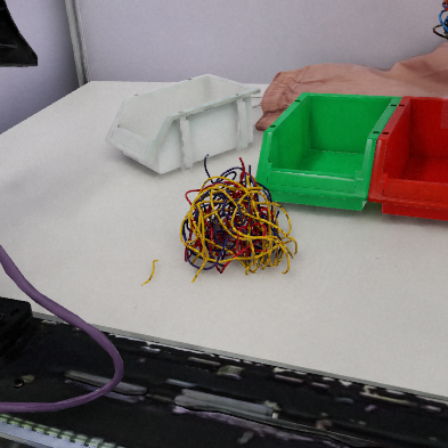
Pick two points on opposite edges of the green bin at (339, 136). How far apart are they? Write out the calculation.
Physical size: about 12.0 cm
Edge pixels: (262, 140), (374, 153)
Size in the image = sqrt((374 - 262)^2 + (153 - 140)^2) = 113 px
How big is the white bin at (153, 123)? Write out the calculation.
Physical size: about 19.1 cm
Edge pixels: (114, 146), (251, 106)
Size in the image = sqrt((251 - 114)^2 + (146 - 106)^2) = 143 px
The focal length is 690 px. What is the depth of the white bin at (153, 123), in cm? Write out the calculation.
Distance = focal length * physical size / size in the image = 690 * 19.1 / 143 = 92.2 cm
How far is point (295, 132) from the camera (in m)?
0.834
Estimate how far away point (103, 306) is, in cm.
63.7
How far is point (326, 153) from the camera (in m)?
0.877
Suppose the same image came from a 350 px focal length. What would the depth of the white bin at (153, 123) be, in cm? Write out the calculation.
Distance = focal length * physical size / size in the image = 350 * 19.1 / 143 = 46.7 cm
